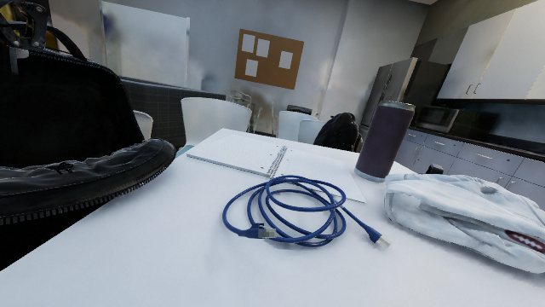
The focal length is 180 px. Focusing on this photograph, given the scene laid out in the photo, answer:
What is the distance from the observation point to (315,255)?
215 mm

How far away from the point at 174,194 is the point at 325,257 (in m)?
0.23

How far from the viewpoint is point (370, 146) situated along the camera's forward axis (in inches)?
18.61

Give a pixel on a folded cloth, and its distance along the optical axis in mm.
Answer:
(519, 239), 249 mm

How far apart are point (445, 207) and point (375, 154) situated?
202 millimetres

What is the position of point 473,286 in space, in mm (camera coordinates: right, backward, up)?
(243, -214, -161)

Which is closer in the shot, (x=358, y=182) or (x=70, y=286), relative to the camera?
(x=70, y=286)

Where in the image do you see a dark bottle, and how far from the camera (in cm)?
(374, 167), 47.2 cm

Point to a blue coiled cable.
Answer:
[260,230]

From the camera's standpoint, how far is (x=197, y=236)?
209mm

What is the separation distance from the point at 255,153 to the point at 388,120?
349mm

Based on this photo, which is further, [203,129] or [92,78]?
[203,129]

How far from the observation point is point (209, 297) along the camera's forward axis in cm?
15.2

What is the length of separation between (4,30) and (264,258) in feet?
1.47

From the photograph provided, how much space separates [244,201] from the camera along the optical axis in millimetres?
291

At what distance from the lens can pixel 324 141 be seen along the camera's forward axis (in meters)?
1.05

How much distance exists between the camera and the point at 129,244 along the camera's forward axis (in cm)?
18.4

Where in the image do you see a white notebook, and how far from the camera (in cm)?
(232, 157), 44.5 cm

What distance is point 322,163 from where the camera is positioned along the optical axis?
0.55 metres

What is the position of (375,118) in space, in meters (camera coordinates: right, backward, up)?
(0.270, -0.468, 0.093)

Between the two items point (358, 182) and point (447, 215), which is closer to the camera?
point (447, 215)
